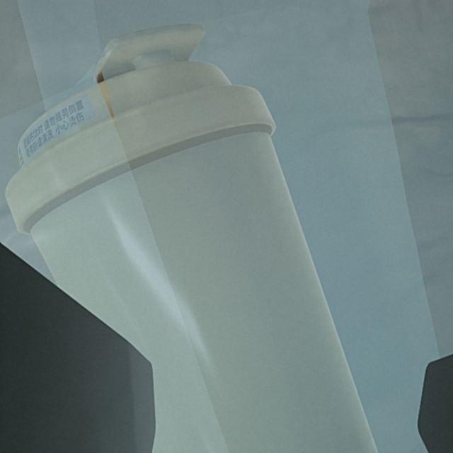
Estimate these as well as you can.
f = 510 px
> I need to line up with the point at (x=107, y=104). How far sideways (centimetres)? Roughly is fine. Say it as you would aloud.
left by four centimetres
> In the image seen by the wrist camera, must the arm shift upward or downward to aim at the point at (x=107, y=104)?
up
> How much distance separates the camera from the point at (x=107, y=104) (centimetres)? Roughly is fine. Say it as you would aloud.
fourteen centimetres
